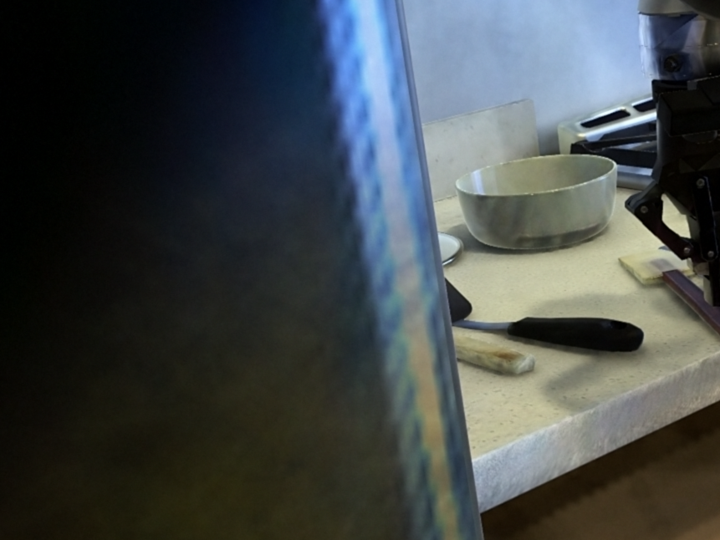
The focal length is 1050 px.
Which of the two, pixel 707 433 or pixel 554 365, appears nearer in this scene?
pixel 554 365

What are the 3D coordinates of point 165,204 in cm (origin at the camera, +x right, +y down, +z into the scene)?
(-6.1, -2.1, 33.2)

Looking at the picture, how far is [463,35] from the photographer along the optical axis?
4.595ft

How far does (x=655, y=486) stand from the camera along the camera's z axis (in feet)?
3.225

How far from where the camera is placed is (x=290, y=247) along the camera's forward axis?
0.364 meters

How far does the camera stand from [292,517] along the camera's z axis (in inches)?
14.86

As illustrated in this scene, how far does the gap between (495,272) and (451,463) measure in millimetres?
654

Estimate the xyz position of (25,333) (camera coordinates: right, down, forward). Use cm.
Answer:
(-9.8, 1.9, 31.0)

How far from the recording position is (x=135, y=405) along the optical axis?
0.334 meters

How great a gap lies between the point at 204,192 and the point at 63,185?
0.047 metres

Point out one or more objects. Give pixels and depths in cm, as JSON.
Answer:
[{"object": "grey bowl", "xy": [532, 207], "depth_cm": 108.5}, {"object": "black spatula", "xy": [615, 334], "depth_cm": 80.3}]

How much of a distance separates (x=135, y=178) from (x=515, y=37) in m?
1.190

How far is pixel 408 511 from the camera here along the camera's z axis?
413mm

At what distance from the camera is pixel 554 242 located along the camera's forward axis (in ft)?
3.616

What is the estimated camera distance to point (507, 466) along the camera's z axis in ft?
2.312

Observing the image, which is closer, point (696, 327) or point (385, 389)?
point (385, 389)

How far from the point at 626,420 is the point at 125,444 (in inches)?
19.68

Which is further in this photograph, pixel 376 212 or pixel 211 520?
pixel 376 212
